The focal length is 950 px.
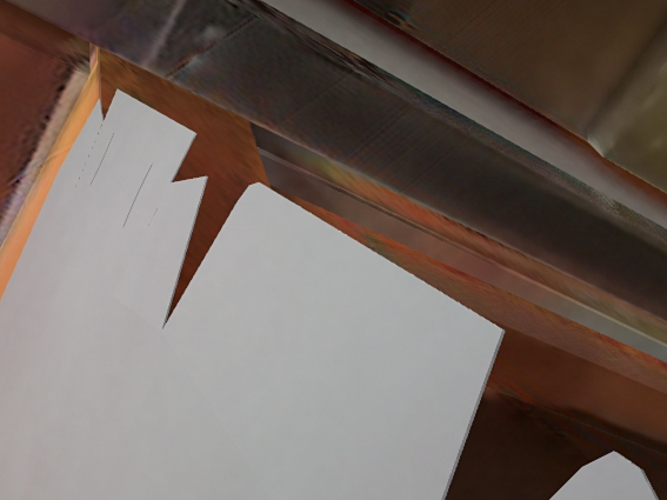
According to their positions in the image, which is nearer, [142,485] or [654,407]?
[142,485]

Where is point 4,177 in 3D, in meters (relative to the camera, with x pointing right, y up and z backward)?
(-0.137, 0.030, -0.403)

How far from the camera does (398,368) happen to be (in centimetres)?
11.4

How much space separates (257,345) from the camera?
0.15 meters

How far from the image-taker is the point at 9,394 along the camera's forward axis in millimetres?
288

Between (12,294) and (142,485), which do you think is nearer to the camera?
(142,485)

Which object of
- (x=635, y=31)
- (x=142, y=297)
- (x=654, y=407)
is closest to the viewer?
(x=142, y=297)

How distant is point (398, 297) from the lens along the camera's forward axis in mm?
121

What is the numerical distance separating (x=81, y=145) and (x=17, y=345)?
0.245 feet

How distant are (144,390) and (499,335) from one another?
106mm

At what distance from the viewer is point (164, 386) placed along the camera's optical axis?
7.10 inches

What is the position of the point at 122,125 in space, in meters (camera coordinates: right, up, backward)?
(-0.064, 0.038, -0.293)

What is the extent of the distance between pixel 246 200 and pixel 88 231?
0.11 m

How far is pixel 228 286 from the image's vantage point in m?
0.17

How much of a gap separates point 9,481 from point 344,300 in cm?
15.6

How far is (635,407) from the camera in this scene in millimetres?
455

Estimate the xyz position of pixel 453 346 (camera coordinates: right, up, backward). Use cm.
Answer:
(1.4, -1.1, -10.6)

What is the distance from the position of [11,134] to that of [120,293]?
194 millimetres

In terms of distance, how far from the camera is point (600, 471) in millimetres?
81

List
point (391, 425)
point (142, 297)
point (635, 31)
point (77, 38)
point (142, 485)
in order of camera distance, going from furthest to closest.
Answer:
1. point (635, 31)
2. point (77, 38)
3. point (142, 297)
4. point (142, 485)
5. point (391, 425)

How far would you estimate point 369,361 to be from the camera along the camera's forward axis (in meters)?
0.12

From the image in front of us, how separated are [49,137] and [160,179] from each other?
0.18 m

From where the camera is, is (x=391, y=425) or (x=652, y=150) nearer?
(x=391, y=425)
